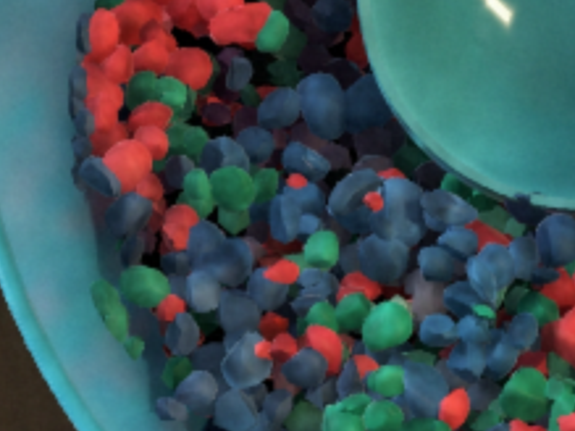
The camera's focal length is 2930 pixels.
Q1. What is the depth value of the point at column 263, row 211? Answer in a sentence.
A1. The distance from the camera to the point at column 263, row 211 is 0.403 m.

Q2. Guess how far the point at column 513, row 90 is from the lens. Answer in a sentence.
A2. The estimated depth of the point at column 513, row 90 from the camera is 0.430 m.

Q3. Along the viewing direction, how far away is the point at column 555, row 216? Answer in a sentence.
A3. From the viewpoint of this photo, the point at column 555, row 216 is 0.393 m away.

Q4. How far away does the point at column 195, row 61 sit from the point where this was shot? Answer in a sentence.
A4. Along the camera's viewing axis, the point at column 195, row 61 is 0.410 m out.

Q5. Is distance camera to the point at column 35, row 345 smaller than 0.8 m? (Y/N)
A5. Y

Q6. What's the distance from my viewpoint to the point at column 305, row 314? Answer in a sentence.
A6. The depth of the point at column 305, row 314 is 0.391 m.

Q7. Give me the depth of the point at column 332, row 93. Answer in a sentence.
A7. Relative to the camera, the point at column 332, row 93 sits at a depth of 0.408 m.

